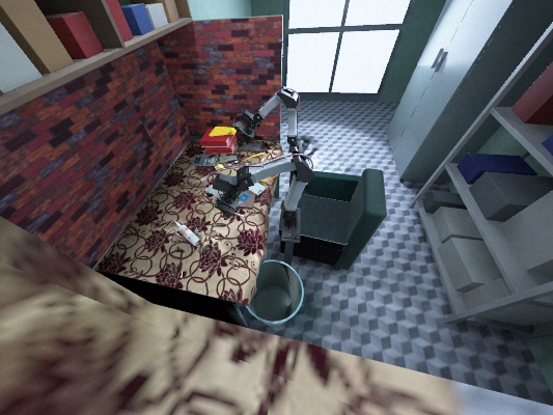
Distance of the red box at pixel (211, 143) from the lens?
about 1.5 meters
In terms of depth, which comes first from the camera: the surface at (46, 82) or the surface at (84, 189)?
the surface at (46, 82)
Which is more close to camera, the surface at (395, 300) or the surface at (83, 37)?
the surface at (83, 37)
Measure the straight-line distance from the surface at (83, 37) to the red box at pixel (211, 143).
about 0.9 meters
